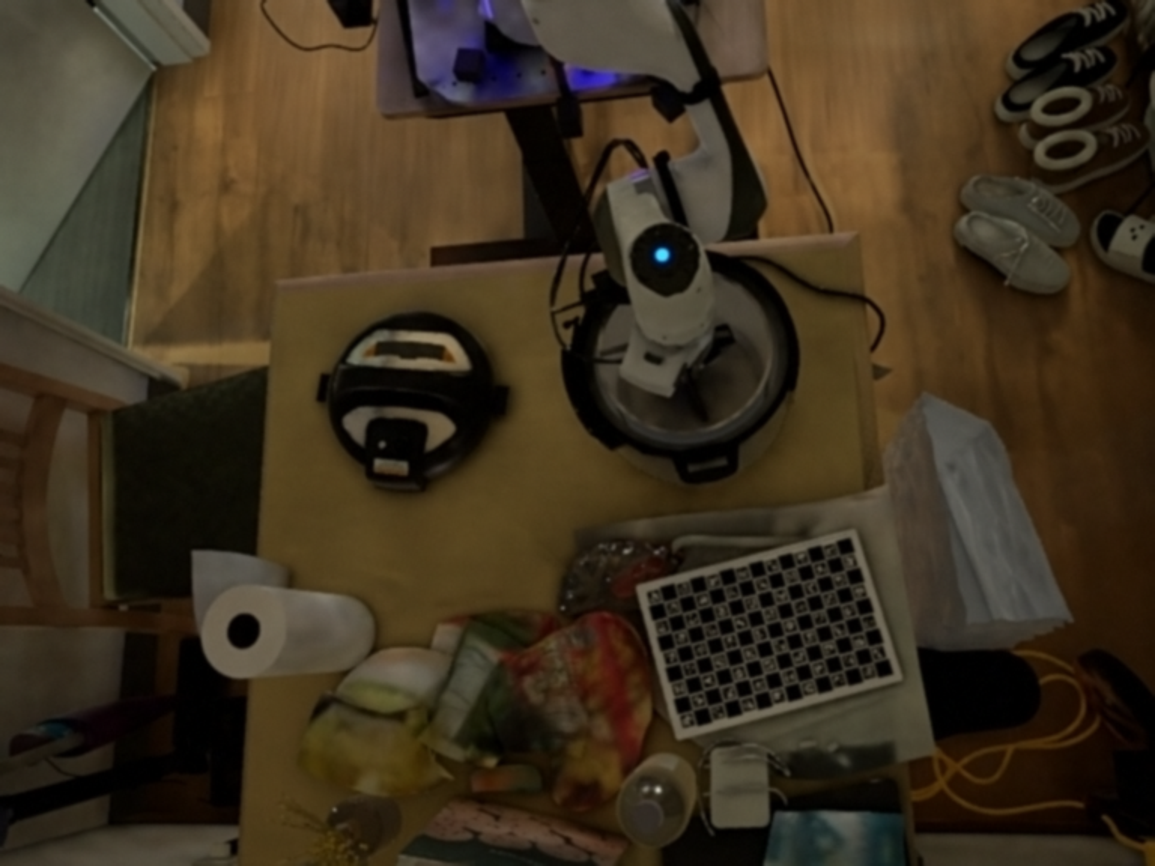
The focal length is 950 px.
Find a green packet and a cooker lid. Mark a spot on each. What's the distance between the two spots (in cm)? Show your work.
Green packet: pixel (472, 729), depth ≈ 124.8 cm
Cooker lid: pixel (432, 417), depth ≈ 136.2 cm
Offset in the image plane ≈ 41.9 cm
Depth offset = 136.2 - 124.8 = 11.4 cm
Total distance = √(offset in the image plane² + depth offset²) = √(41.9² + 11.4²) = 43.4 cm
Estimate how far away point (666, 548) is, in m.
1.292
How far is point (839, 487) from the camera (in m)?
1.289
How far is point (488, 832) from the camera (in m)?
1.142
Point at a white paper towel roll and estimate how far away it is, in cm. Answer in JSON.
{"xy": [251, 632], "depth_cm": 115.0}
